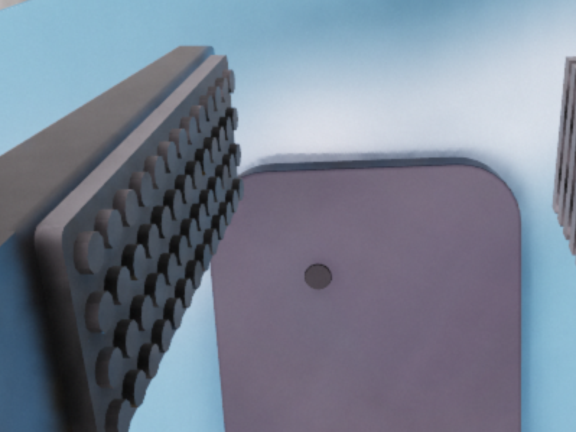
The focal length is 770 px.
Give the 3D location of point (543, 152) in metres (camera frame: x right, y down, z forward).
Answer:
(0.069, -0.017, 0.201)

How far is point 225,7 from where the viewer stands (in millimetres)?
203

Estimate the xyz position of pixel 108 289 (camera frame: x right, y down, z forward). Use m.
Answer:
(-0.014, 0.006, 0.064)

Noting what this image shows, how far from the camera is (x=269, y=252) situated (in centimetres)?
20.4

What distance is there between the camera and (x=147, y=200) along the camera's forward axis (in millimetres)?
71

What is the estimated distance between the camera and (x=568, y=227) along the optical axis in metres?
0.10

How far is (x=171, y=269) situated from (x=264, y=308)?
0.432 feet

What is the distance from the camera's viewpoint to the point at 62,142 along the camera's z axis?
71mm

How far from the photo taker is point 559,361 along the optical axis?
215mm

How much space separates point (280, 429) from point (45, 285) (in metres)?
0.17

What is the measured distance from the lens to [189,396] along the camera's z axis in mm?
231

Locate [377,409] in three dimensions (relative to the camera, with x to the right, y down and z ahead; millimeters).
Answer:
(25, 53, 212)

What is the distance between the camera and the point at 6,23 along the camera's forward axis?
8.28 inches

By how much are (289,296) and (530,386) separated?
0.08 m

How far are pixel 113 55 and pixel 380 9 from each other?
0.07m

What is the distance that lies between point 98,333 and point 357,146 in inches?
5.92

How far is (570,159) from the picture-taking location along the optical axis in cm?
9.3
